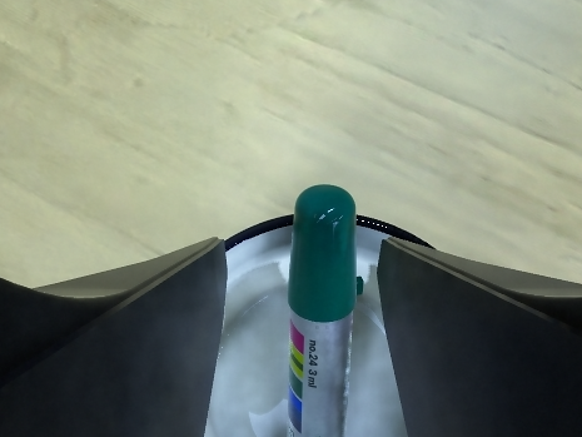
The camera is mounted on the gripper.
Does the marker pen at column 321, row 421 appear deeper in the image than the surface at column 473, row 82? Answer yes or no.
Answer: no
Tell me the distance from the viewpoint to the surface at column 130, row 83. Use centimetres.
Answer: Depth: 25.6 centimetres.
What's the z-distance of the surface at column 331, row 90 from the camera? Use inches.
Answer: Approximately 10.1 inches.
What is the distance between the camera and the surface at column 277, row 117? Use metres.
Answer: It's 0.253 metres away.
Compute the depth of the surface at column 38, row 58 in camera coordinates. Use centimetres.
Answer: Around 25.9 centimetres.
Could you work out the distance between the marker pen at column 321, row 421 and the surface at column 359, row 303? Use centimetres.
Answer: About 6.1 centimetres.
